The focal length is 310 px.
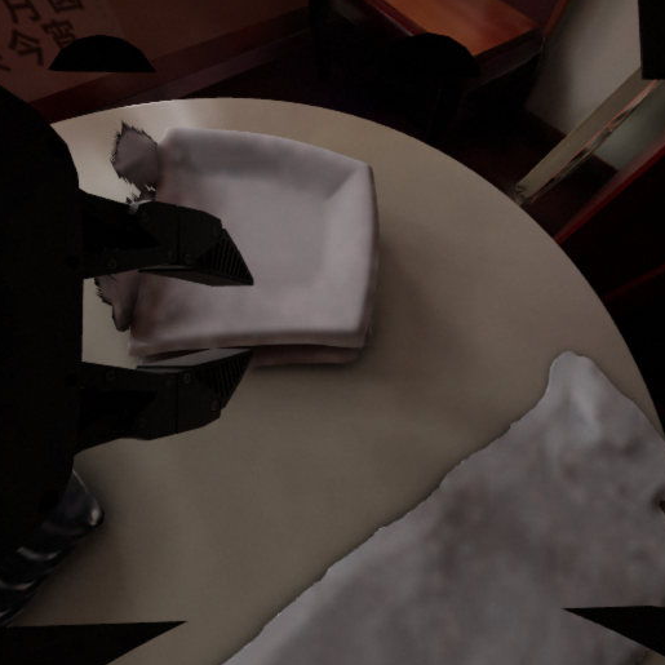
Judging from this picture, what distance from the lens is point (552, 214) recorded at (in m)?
1.194

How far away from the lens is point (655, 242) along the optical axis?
651 millimetres

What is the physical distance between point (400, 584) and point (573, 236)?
95.6 cm

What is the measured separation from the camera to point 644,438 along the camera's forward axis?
249 millimetres

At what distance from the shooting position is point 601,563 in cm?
22.8

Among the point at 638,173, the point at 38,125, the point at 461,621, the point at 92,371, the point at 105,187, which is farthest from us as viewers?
the point at 638,173

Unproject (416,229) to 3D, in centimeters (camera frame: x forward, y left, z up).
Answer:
(33.2, -9.7, 11.9)

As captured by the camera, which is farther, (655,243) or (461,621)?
(655,243)

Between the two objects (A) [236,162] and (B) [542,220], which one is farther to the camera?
(B) [542,220]

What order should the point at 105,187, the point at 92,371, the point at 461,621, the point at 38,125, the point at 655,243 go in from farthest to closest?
1. the point at 655,243
2. the point at 105,187
3. the point at 461,621
4. the point at 92,371
5. the point at 38,125

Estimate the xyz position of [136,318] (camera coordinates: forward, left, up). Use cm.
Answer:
(26.5, 15.2, 1.4)

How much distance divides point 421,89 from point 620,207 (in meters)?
1.057

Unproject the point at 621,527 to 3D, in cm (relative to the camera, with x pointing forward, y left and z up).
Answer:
(23.4, -22.8, -15.1)

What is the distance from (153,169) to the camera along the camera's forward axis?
10.97 inches

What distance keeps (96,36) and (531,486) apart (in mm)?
318

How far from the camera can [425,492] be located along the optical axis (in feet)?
0.829

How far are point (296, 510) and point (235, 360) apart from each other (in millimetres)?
139

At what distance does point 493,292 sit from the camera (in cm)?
30.7

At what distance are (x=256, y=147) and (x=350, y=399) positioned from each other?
24.6 cm

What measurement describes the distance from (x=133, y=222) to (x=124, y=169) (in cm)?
19.3

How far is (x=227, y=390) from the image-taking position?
6.83 inches

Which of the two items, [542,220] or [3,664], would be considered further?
[542,220]

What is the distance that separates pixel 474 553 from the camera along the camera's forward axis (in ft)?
0.766
